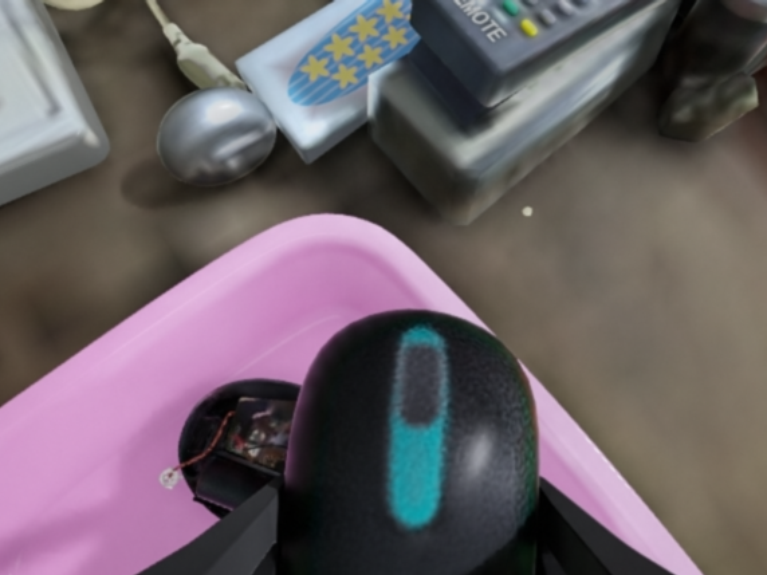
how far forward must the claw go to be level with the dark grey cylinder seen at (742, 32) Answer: 109 mm.
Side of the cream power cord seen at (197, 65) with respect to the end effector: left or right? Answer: Left.
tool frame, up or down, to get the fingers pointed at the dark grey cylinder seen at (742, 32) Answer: Up.
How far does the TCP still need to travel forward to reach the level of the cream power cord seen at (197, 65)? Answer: 150 mm.
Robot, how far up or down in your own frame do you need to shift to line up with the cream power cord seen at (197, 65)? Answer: 107 mm up.
